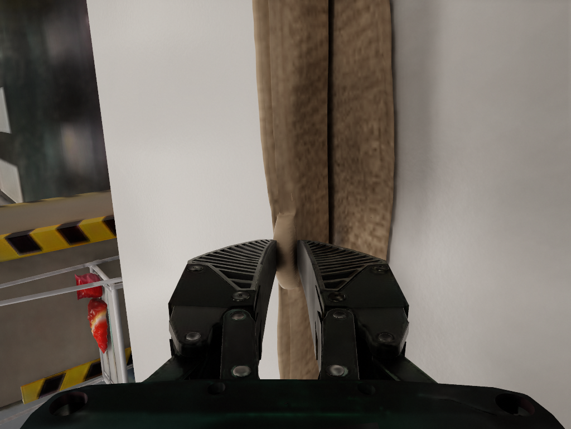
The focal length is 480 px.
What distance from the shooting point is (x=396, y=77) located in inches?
8.24

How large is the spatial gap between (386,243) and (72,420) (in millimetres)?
174

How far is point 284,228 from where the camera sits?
202 mm

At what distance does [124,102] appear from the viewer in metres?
0.459

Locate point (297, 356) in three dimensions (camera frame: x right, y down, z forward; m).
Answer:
(0.006, 0.072, 0.243)

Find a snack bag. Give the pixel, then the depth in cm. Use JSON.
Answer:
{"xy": [100, 332], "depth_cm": 189.7}

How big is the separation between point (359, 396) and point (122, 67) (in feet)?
1.442

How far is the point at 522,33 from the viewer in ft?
0.542

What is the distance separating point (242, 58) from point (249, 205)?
0.094 m

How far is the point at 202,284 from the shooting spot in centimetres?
14.5

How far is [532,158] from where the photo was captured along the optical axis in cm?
17.0

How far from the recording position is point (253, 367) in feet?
0.346

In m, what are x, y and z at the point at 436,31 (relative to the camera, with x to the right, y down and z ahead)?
(0.060, -0.073, 0.190)

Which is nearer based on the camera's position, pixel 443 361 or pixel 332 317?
pixel 332 317

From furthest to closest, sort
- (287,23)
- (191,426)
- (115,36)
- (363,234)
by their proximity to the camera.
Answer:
(115,36)
(363,234)
(287,23)
(191,426)

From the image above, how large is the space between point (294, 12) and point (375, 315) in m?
0.136

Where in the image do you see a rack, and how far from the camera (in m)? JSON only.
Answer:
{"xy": [115, 348], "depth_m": 1.898}

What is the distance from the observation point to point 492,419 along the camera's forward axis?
70mm

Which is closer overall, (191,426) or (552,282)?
(191,426)
